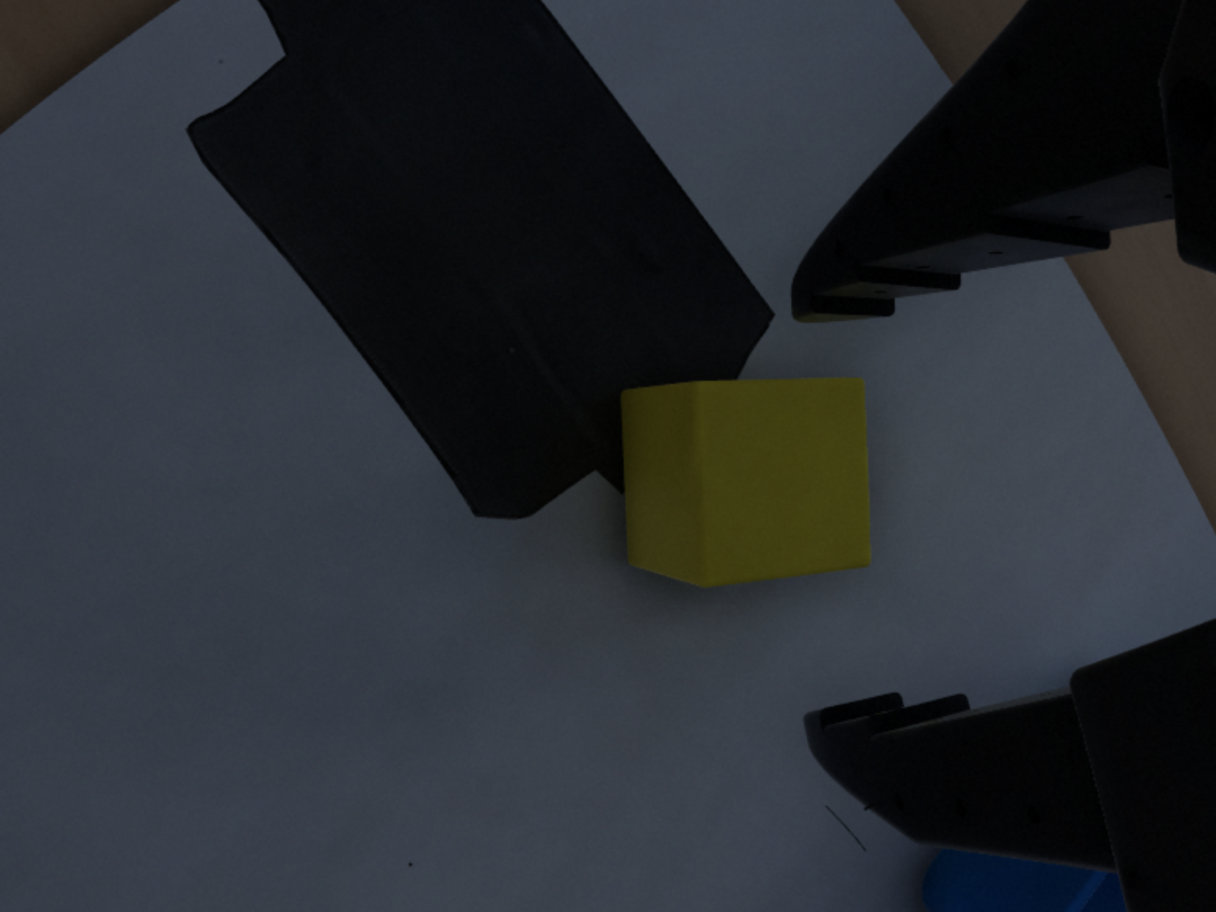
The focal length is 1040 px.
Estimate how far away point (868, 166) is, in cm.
16.4
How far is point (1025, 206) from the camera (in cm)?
7.8
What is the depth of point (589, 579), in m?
0.143
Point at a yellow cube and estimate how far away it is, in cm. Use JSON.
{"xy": [778, 506], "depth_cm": 12.7}
